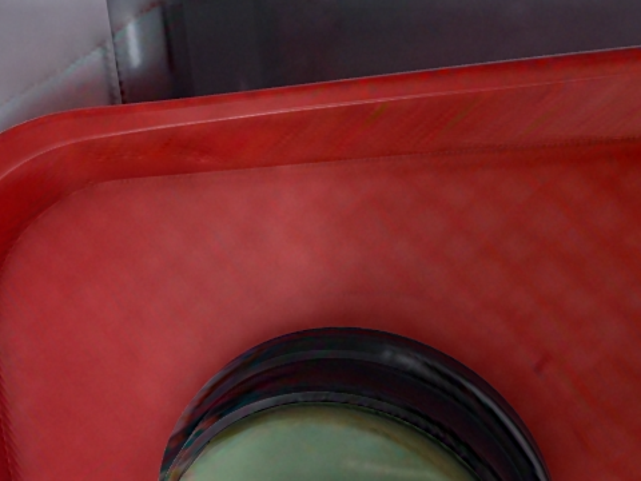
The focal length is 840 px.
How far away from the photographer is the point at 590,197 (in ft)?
0.553

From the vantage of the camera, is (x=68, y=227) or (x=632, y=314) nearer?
(x=632, y=314)

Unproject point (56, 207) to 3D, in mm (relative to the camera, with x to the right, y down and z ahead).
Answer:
(-61, -8, 193)

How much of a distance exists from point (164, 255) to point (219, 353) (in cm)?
2.6

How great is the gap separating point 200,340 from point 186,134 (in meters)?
0.050

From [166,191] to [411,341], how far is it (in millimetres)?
63

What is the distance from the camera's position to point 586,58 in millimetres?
149

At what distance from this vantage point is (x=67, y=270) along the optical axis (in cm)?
19.6

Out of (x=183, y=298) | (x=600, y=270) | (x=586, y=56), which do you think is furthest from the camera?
(x=183, y=298)

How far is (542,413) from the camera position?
0.591ft

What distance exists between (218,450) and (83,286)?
0.057 metres

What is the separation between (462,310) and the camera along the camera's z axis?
0.179 metres

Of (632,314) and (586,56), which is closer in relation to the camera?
(586,56)

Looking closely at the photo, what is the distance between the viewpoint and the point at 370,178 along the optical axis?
177 mm

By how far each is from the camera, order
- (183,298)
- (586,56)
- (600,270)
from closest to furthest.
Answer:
(586,56) → (600,270) → (183,298)

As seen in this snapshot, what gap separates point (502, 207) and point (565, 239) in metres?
0.014

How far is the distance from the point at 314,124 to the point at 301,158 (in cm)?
1.4

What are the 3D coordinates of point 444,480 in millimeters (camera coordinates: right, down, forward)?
(22, 43, 154)

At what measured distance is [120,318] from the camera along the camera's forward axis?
19.6cm

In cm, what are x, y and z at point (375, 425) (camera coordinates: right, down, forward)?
(1.0, 3.4, 15.7)

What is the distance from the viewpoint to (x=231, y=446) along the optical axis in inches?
6.36

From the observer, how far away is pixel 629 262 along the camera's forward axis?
6.68 inches
